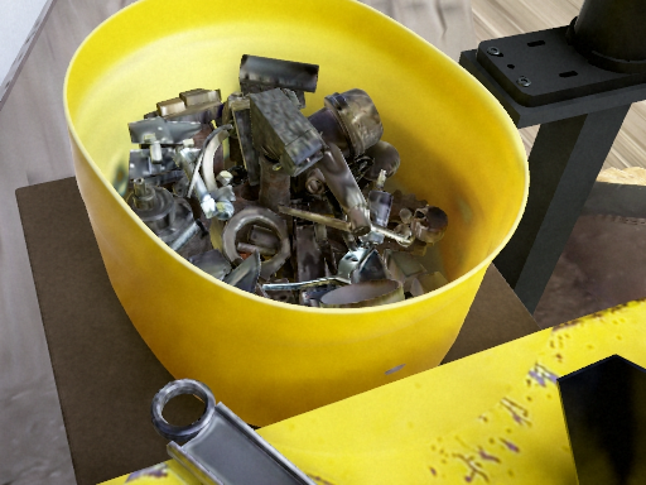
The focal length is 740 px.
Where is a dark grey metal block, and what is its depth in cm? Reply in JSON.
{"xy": [284, 125], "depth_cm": 44.9}
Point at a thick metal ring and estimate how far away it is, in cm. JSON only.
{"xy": [279, 229], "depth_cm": 48.0}
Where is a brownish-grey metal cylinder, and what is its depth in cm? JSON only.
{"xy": [346, 133], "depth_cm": 47.9}
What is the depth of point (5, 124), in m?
1.255
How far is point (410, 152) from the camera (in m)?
0.523
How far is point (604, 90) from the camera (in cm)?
52.3
